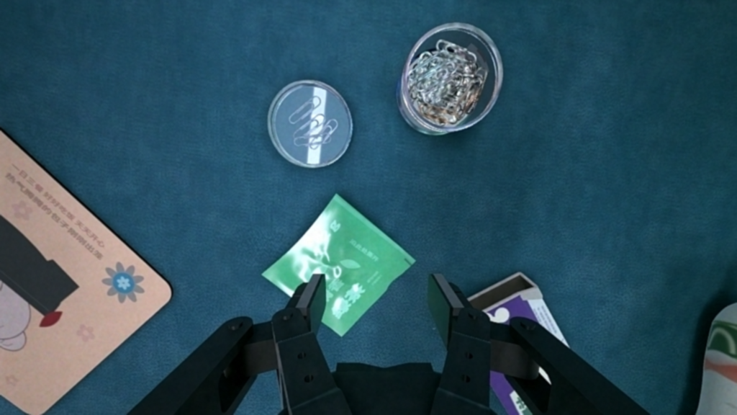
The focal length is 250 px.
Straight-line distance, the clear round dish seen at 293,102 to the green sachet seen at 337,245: 4 inches.
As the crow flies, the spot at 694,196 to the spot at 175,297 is 17 inches.
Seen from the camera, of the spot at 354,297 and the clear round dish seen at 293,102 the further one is the spot at 354,297.
